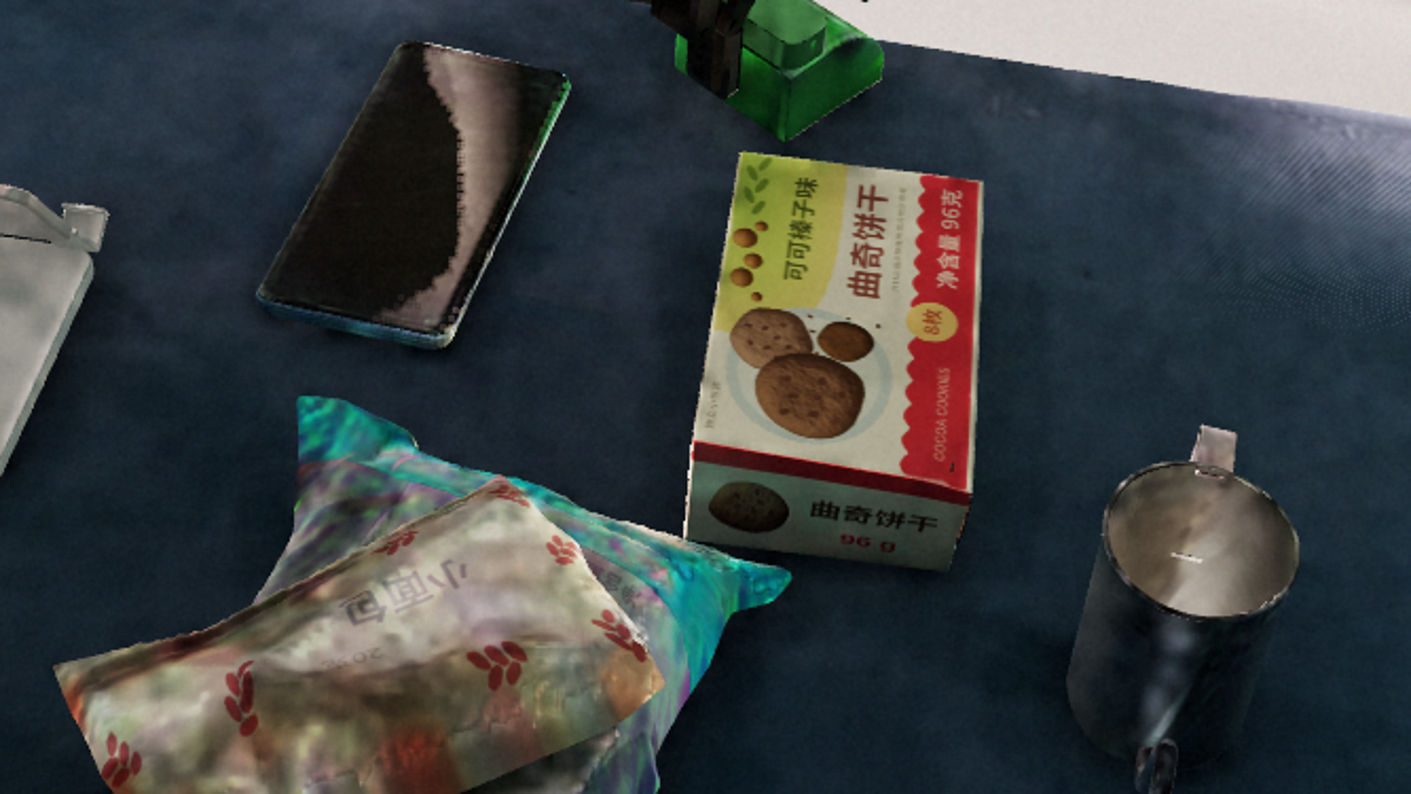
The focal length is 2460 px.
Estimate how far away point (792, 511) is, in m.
0.86
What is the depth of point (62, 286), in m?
0.91
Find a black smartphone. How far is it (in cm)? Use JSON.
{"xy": [436, 125], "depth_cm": 100.1}
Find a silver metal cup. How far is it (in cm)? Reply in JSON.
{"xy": [1215, 608], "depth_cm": 85.7}
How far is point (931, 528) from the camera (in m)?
0.86
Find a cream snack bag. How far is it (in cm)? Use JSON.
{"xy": [487, 632], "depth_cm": 71.7}
